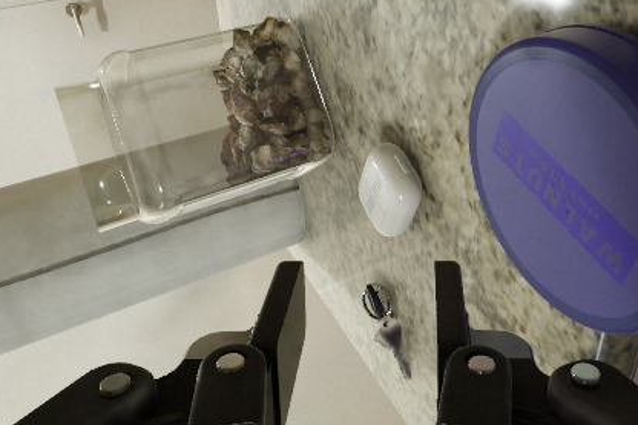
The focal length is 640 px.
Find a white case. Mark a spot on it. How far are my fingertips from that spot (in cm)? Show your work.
Where the fingertips would meet: pixel (371, 295), depth ≈ 16.4 cm
White case: pixel (388, 197), depth ≈ 37.4 cm
Ahead = object depth − fingertip depth = 37.4 − 16.4 = 21.0 cm
Right of the fingertips ≈ -0.1 cm
Down from the fingertips ≈ 0.0 cm
Distance = √(ahead² + right² + down²) = √(21.0² + (-0.1)² + 0.0²) = 21.0 cm
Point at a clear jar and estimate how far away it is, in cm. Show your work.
Pixel: (212, 98)
Edge pixels: (75, 157), (315, 80)
Size in pixels = √((315 − 75)² + (157 − 80)²) = 252 px
Real size ≈ 16.5 cm
Distance = focal length × real size / size in pixels = 640 × 16.5 / 252 = 41.9 cm
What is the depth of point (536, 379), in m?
0.120
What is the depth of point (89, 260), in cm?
51.5
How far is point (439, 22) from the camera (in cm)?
31.8
